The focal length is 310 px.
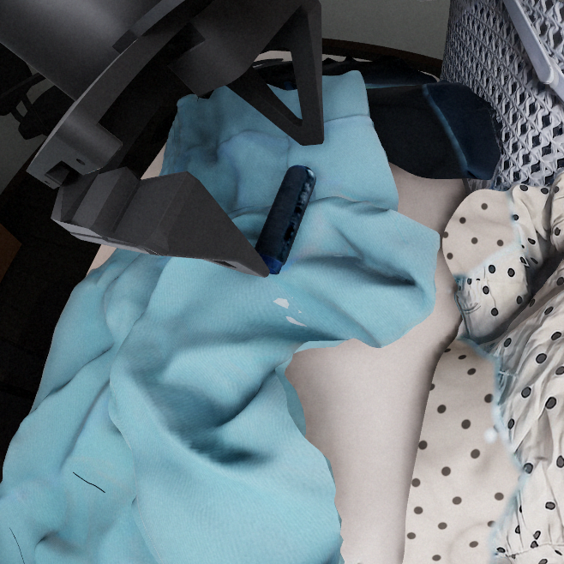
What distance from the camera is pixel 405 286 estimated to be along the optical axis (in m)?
0.134

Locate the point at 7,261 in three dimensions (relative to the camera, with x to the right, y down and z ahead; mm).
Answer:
(-1308, -99, 1095)

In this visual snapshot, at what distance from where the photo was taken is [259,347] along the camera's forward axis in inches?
5.43

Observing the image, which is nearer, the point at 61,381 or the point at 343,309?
the point at 343,309

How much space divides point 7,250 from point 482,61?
1.723 m

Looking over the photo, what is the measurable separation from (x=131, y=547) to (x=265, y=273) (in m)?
0.169

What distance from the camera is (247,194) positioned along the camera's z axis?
0.190 metres

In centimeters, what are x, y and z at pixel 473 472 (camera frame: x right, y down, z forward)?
(8.9, 8.8, 10.8)

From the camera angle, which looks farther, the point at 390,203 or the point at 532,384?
the point at 390,203

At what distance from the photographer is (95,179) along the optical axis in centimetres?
8.8

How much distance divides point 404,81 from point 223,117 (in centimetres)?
25.8

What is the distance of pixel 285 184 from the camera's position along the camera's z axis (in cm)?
15.9

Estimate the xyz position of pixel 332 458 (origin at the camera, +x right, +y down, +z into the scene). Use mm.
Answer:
(31, 106, 167)

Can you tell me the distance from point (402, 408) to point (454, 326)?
0.234ft

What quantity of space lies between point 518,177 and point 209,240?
22.4 cm

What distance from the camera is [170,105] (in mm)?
1675

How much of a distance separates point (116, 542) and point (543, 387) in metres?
0.223

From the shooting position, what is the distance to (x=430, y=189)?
26.1 centimetres

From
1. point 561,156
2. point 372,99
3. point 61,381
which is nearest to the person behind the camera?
point 561,156

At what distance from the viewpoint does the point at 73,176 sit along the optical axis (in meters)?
0.089

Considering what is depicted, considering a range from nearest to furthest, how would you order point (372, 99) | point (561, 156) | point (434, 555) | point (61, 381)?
point (434, 555) < point (561, 156) < point (61, 381) < point (372, 99)

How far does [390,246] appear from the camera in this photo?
0.466 feet

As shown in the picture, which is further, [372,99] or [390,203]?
[372,99]
